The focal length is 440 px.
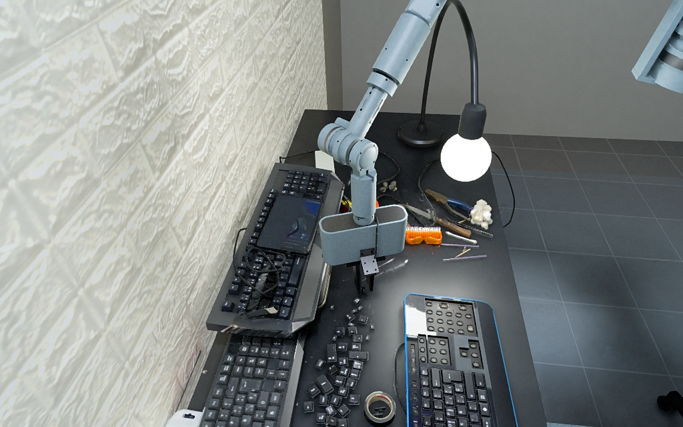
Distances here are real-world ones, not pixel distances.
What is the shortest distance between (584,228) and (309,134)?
1.56 meters

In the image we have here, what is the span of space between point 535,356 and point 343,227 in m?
1.27

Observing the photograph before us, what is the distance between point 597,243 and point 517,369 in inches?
64.12

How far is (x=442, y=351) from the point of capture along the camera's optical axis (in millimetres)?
791

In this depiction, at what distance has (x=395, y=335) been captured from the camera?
83.8 cm

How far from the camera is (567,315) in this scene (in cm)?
181.2

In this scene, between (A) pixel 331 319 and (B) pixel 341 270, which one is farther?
(B) pixel 341 270

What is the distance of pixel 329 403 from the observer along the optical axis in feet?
2.41

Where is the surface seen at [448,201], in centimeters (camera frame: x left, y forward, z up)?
(-27.0, 111.8, 3.1)

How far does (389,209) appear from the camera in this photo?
808 mm

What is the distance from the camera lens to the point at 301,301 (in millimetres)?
805

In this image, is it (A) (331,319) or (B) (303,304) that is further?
(A) (331,319)

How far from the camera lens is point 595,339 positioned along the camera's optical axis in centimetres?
172.4

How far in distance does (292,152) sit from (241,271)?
0.57 m

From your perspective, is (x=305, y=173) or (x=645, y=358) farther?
(x=645, y=358)

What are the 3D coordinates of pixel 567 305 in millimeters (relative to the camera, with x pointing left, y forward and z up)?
(-941, 1847, -385)

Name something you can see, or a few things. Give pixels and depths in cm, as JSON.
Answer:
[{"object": "black keyboard", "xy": [474, 375], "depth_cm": 75.4}, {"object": "clear tape roll", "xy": [391, 416], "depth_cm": 70.3}, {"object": "tablet", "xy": [289, 217], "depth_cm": 94.6}, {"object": "gooseneck desk lamp", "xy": [468, 151], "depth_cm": 76.2}]

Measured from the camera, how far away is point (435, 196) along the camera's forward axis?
113.5 cm
